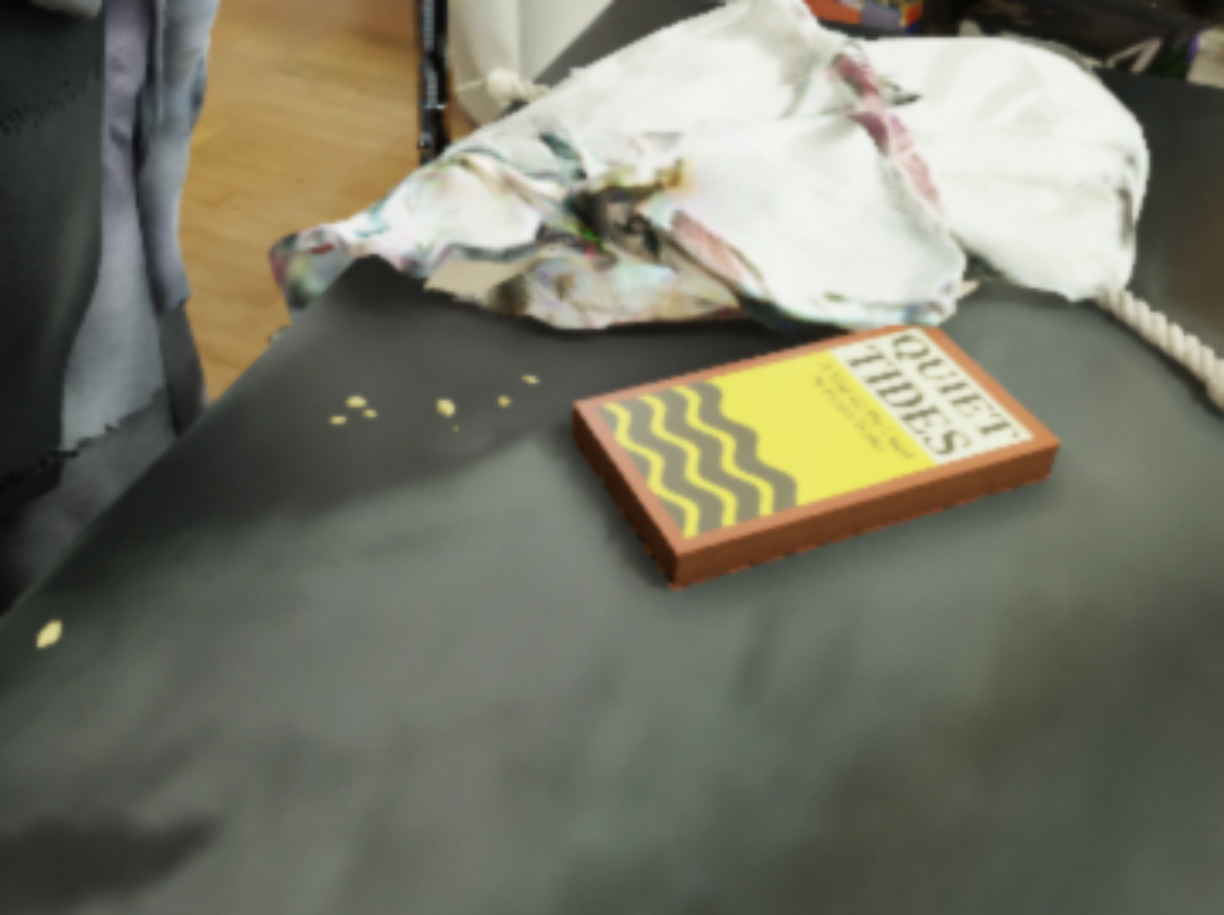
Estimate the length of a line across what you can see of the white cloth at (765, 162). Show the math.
Physical size ≈ 36.0 cm
Endpoints: (444, 150), (1145, 177)
Size in pixels = √((1145 - 444)² + (177 - 150)²) = 702 px
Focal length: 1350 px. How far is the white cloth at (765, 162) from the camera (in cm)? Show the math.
Depth = focal length × physical size / size in pixels = 1350 × 36.0 / 702 = 69.2 cm
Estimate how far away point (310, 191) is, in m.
1.70
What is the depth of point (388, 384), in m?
0.63
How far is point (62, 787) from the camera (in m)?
0.46
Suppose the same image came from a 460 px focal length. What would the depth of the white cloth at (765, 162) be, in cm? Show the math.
Depth = focal length × physical size / size in pixels = 460 × 36.0 / 702 = 23.6 cm
